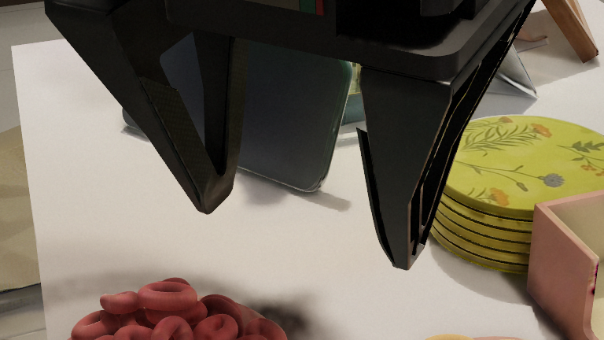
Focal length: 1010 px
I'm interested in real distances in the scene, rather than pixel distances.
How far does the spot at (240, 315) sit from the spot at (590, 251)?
~15.4 centimetres
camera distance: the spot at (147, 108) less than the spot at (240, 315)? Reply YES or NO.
YES
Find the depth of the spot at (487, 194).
~49.1 centimetres
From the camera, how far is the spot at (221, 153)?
~29.8 centimetres
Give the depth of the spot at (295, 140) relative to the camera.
~56.9 centimetres
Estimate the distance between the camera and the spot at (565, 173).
~50.6 centimetres
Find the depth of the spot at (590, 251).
~42.8 centimetres
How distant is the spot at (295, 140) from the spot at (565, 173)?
~15.1 centimetres
